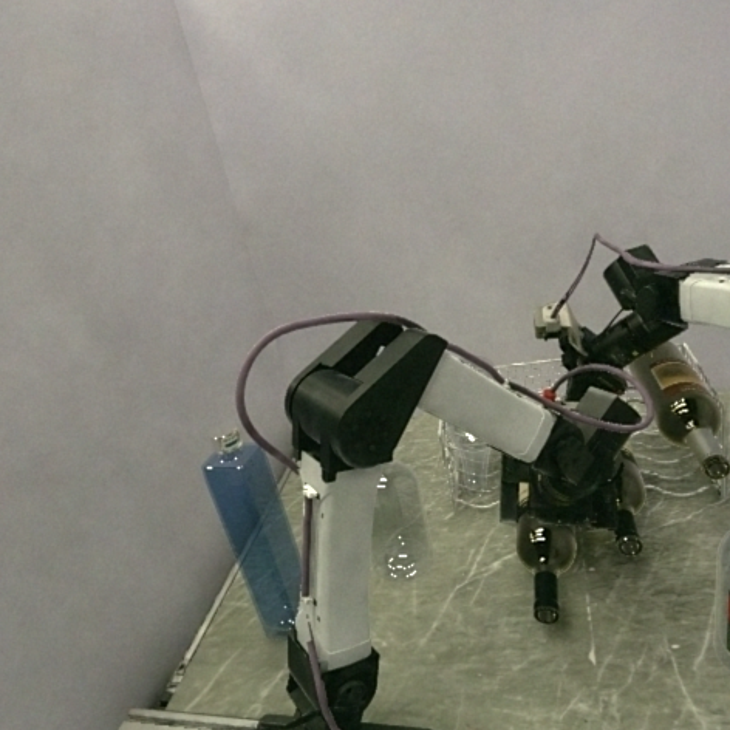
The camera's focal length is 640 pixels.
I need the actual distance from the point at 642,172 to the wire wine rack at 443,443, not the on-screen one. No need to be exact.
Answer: The Euclidean distance from the point at 642,172 to the wire wine rack at 443,443 measures 0.54 m.
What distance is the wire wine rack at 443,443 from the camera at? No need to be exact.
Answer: The z-distance from the camera to the wire wine rack at 443,443 is 0.95 m.
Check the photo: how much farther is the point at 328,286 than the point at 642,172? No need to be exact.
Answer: Compared with the point at 642,172, the point at 328,286 is farther from the lens by 0.19 m.
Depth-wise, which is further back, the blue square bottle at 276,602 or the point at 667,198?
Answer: Of the two, the blue square bottle at 276,602 and the point at 667,198, the farther is the point at 667,198.
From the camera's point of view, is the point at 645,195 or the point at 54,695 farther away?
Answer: Comparing how far the point at 54,695 and the point at 645,195 are from the camera, the farther is the point at 645,195.
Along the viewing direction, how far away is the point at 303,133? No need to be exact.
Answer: The camera is separated from the point at 303,133 by 1.13 m.
